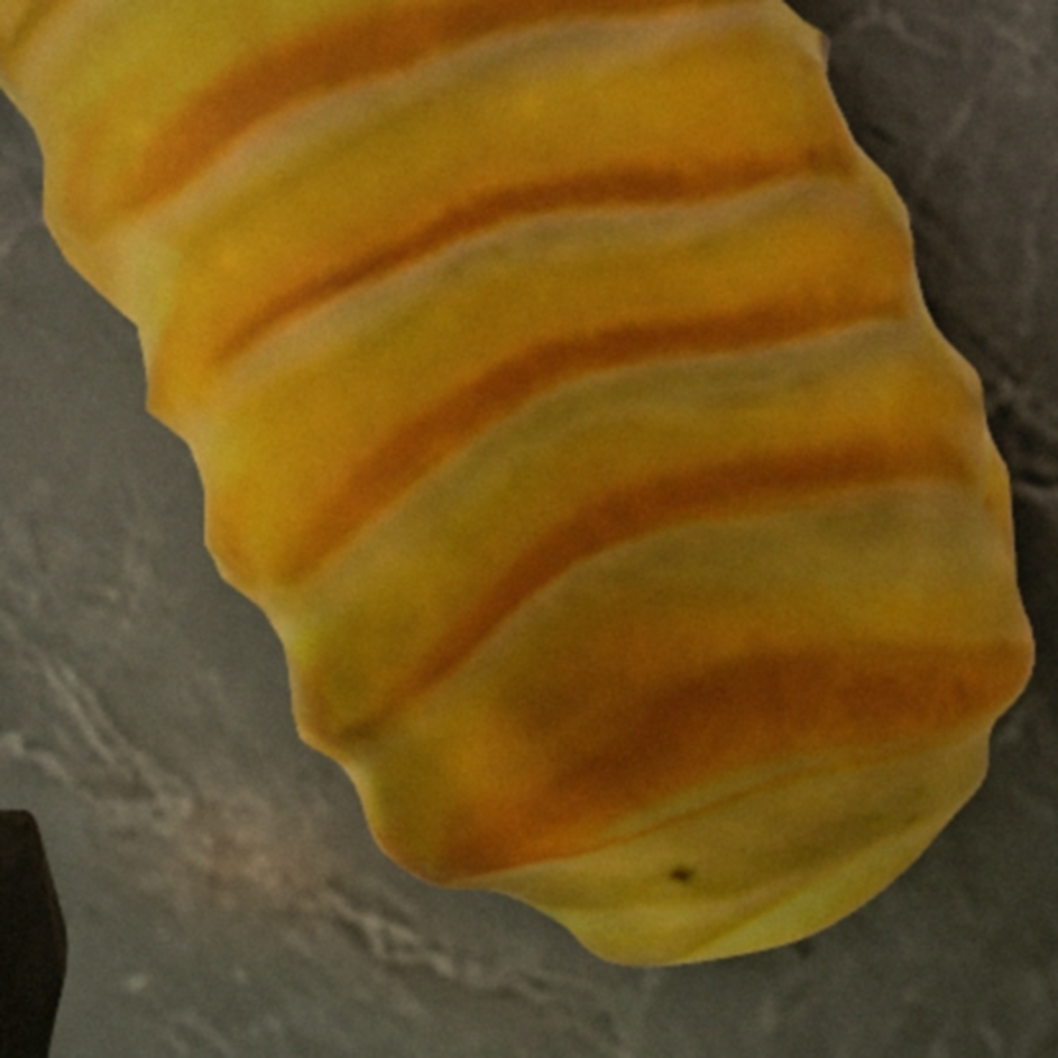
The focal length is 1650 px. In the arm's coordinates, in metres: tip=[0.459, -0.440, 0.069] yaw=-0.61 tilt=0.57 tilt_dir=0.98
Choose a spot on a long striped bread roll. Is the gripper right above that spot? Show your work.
Long striped bread roll: at (548, 111)
Where the gripper would land: (786, 812)
Offset right in the image ≈ -0.017 m
Offset up in the image ≈ 0.053 m
Image right, in the arm's axes = (cos(yaw), sin(yaw)) = (cos(-0.61), sin(-0.61)) = (0.820, -0.573)
Image up, in the arm's axes = (-sin(yaw), cos(yaw)) = (0.573, 0.820)
Move = offset right × image right + offset up × image up = -0.017 × (0.820, -0.573) + 0.053 × (0.573, 0.820) = (0.016, 0.053) m
Goal = tip + move = (0.459, -0.440) + (0.016, 0.053) = (0.475, -0.387) m
Length of the move = √(0.016² + 0.053²) = 0.055 m
Lined up (within 0.02 m)? 0.055 ≥ 0.02, so no
